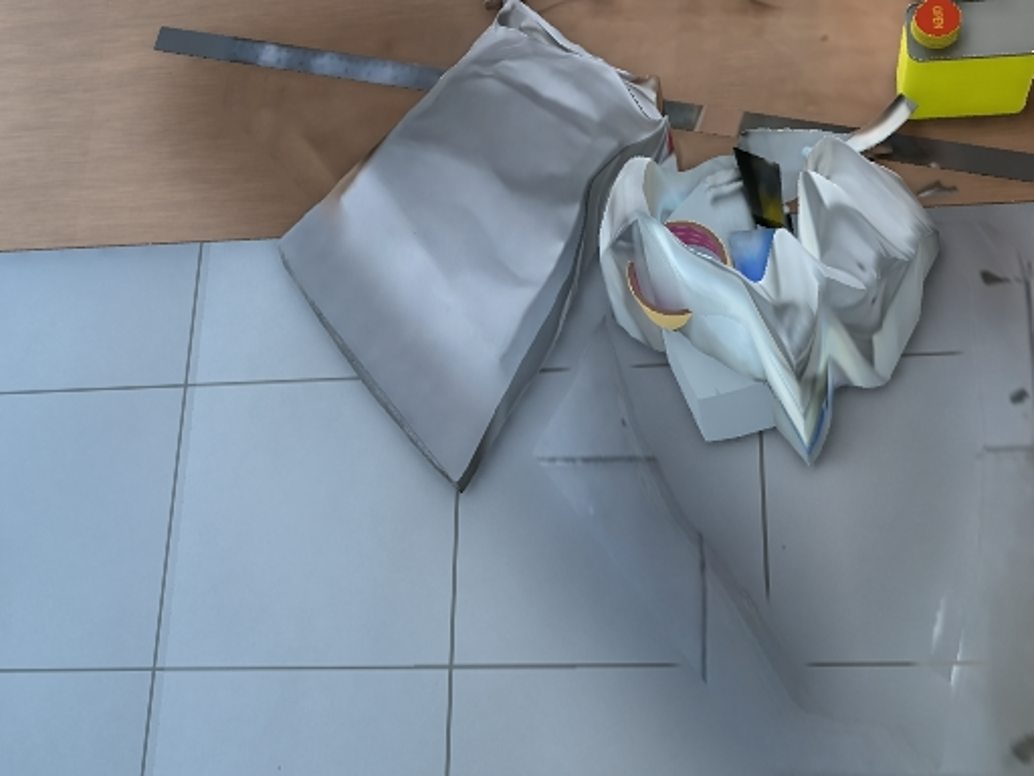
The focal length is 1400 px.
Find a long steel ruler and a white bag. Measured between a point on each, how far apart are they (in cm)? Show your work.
Long steel ruler: at (275, 57), depth ≈ 145.0 cm
White bag: at (845, 273), depth ≈ 114.5 cm
Offset across the image ≈ 57.6 cm
Depth offset = 145.0 − 114.5 = 30.5 cm
Straight-line distance = √(offset across the image² + depth offset²) = √(57.6² + 30.5²) = 65.2 cm
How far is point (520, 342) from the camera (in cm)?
126.0
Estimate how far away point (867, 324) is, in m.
1.167
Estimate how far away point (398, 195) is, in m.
1.335
